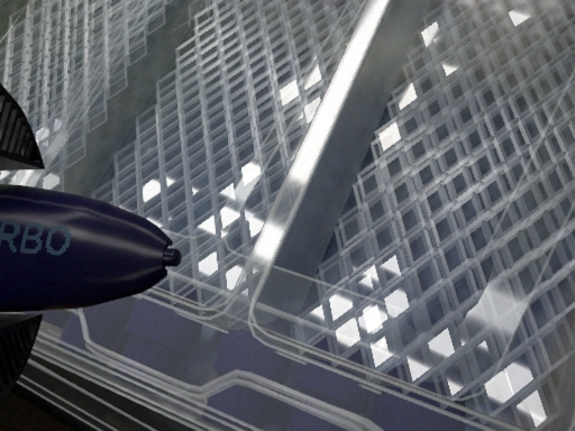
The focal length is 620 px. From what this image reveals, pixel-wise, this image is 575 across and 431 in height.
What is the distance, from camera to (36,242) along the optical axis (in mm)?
162

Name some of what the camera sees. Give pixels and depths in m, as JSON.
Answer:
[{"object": "blue-purple plastic casing", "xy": [116, 259], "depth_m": 0.163}]

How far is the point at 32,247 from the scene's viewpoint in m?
0.162

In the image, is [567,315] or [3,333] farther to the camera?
[567,315]

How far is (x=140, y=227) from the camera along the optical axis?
16.8 cm

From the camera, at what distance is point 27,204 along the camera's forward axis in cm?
16.7

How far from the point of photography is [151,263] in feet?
0.542

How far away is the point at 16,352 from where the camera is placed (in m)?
0.161

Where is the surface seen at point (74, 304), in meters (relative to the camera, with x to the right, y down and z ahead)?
(-0.057, 0.024, 0.166)

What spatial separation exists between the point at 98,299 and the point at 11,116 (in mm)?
52

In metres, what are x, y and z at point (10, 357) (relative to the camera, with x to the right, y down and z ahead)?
(-0.070, 0.036, 0.158)

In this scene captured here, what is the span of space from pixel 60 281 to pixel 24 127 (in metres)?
0.042

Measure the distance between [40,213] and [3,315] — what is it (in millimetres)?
32

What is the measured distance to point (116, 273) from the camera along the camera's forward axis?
0.163m

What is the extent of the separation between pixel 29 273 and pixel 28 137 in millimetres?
37

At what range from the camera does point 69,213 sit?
16.6 centimetres
